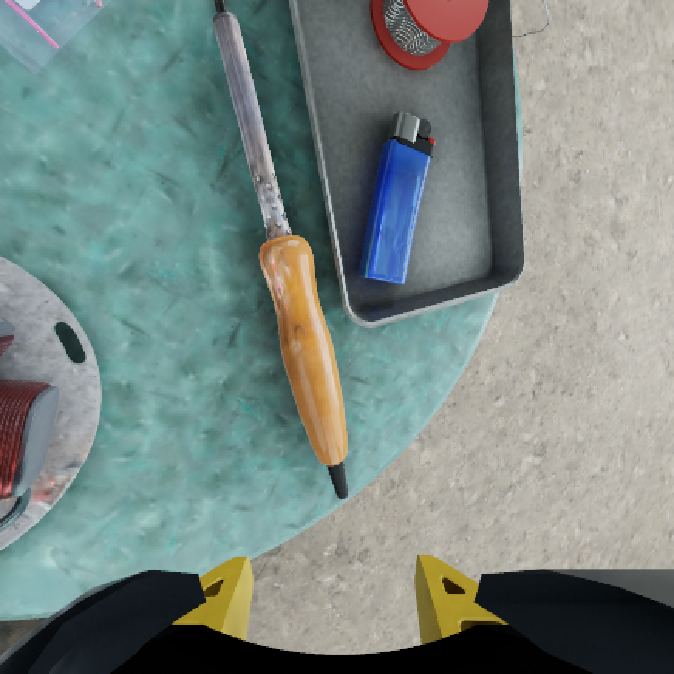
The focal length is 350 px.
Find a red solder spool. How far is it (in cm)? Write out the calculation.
Pixel: (415, 36)
Endpoints: (369, 7), (488, 7)
Size in pixels = 488 - 369 = 119 px
Real size ≈ 5.2 cm
Depth = focal length · real size / size in pixels = 350 · 5.2 / 119 = 15.3 cm
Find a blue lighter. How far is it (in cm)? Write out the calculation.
Pixel: (399, 207)
Endpoints: (379, 279), (415, 117)
Size in pixels = √((415 - 379)² + (279 - 117)²) = 166 px
Real size ≈ 7.9 cm
Depth = focal length · real size / size in pixels = 350 · 7.9 / 166 = 16.7 cm
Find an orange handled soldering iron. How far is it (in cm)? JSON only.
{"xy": [319, 390], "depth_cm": 15.9}
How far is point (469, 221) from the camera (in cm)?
20.1
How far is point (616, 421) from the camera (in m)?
1.067
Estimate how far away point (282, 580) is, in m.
0.729
